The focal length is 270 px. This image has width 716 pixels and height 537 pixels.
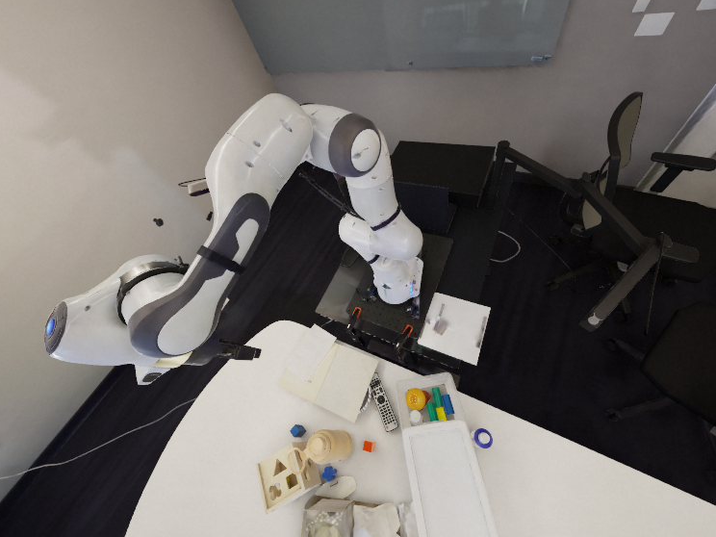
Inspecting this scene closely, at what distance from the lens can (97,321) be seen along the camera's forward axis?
372 millimetres

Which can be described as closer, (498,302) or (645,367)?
(645,367)

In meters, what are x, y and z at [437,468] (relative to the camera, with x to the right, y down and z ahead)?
(0.236, 0.589, 0.798)

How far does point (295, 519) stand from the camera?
92.2 cm

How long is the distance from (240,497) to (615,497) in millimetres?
1196

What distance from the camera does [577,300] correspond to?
5.634 ft

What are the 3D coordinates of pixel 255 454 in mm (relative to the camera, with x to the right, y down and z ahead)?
(-395, 719, 1059)

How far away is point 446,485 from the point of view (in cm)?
77.3

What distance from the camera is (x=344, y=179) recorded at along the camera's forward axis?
97.8 centimetres

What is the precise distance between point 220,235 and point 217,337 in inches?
10.75

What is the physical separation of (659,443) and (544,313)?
0.76 metres

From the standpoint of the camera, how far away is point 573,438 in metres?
1.39

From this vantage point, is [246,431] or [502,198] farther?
[502,198]

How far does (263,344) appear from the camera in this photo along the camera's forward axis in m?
1.30

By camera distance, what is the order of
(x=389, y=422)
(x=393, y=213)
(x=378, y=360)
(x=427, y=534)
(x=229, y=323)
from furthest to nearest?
1. (x=229, y=323)
2. (x=378, y=360)
3. (x=389, y=422)
4. (x=427, y=534)
5. (x=393, y=213)

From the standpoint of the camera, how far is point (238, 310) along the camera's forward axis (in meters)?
2.40

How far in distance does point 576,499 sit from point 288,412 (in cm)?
97.7
